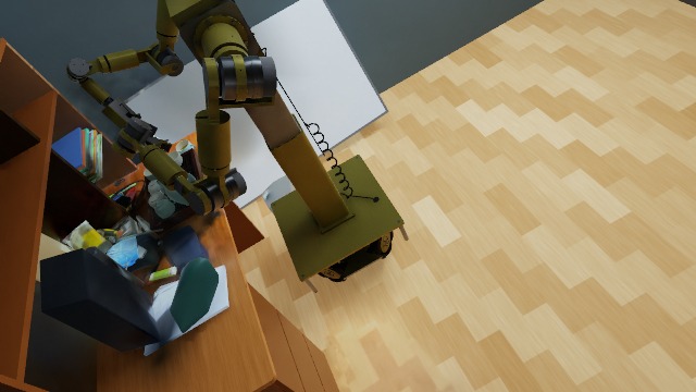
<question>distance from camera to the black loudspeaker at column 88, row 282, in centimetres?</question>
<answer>120</answer>
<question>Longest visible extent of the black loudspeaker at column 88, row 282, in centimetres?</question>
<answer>36</answer>
